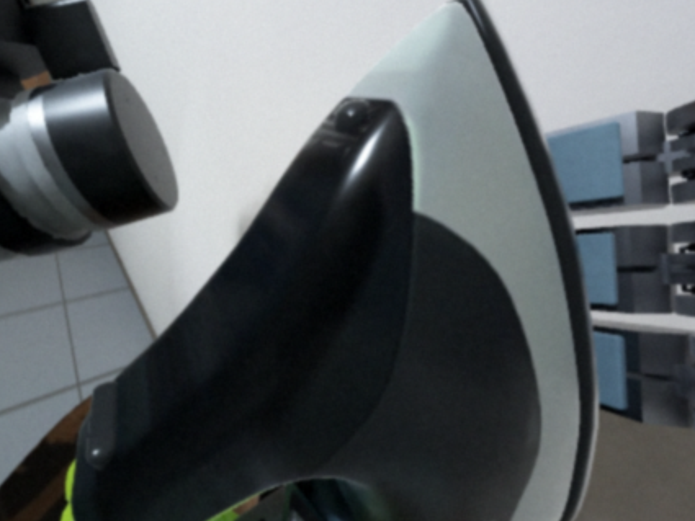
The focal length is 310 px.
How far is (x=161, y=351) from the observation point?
0.070 metres

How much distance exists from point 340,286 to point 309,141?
0.115ft

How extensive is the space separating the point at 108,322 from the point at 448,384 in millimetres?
1754

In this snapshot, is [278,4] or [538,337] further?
[278,4]

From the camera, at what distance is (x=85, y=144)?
114 millimetres

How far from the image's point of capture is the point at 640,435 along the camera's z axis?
0.209m

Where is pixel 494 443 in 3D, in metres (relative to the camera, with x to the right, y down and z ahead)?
(0.029, 0.038, 0.072)

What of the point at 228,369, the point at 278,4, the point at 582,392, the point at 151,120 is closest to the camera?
the point at 228,369

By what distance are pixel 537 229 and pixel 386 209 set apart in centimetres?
3.2

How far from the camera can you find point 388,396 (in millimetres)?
65

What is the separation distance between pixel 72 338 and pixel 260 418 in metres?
1.701

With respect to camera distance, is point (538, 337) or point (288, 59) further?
point (288, 59)

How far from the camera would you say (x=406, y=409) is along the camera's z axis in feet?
0.214

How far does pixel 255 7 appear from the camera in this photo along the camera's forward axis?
0.356 m

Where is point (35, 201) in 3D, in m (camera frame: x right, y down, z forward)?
(-0.141, -0.026, 0.117)

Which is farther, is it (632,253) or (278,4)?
(278,4)

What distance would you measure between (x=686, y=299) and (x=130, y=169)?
19.7 centimetres

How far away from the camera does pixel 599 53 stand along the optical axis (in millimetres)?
182

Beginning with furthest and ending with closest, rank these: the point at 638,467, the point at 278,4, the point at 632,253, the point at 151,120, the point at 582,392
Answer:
1. the point at 278,4
2. the point at 638,467
3. the point at 151,120
4. the point at 632,253
5. the point at 582,392

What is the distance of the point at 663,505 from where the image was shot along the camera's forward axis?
210mm

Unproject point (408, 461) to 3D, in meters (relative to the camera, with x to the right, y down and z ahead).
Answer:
(0.011, 0.042, 0.069)

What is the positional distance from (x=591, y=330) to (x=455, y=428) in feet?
0.122

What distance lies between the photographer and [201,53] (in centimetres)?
47.1
